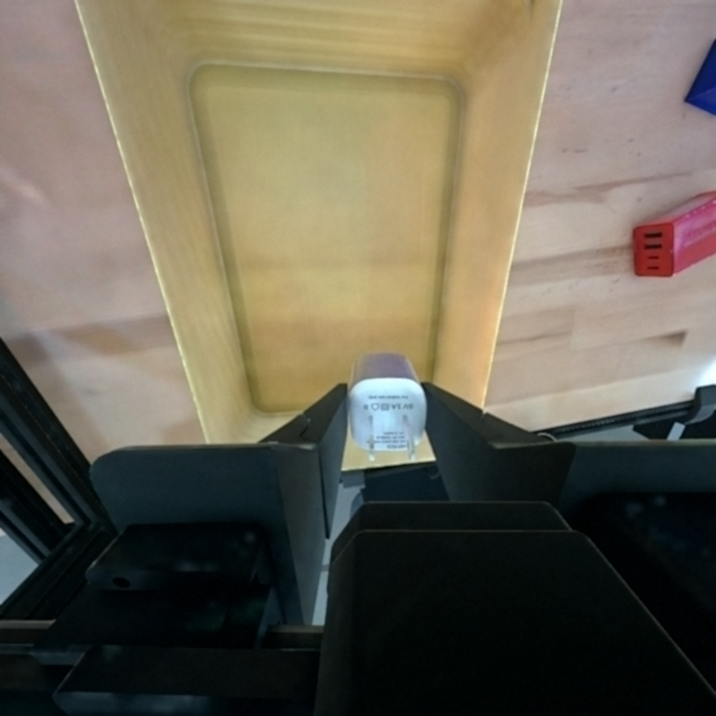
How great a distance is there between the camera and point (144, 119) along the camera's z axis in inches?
4.20

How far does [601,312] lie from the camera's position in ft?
0.74

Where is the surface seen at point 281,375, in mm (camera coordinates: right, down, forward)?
(-66, 15, 207)

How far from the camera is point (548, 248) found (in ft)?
0.65

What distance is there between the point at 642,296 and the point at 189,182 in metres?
0.38

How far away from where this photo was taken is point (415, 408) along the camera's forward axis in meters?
0.09

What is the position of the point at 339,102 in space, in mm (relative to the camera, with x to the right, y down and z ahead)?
(-11, -159, 149)

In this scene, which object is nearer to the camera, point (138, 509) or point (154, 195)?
point (138, 509)

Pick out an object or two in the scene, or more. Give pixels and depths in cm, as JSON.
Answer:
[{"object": "red adapter", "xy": [678, 241], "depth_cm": 18.2}]

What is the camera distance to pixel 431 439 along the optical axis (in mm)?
92

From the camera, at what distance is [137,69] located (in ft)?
0.34

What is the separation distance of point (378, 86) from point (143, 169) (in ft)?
0.47

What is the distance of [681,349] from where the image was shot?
0.25 m

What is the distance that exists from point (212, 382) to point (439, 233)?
192mm

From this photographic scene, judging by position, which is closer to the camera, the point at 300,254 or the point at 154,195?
the point at 154,195

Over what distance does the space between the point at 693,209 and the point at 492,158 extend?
17.8 centimetres

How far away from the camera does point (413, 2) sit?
0.363 ft

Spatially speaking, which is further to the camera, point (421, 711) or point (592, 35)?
point (592, 35)
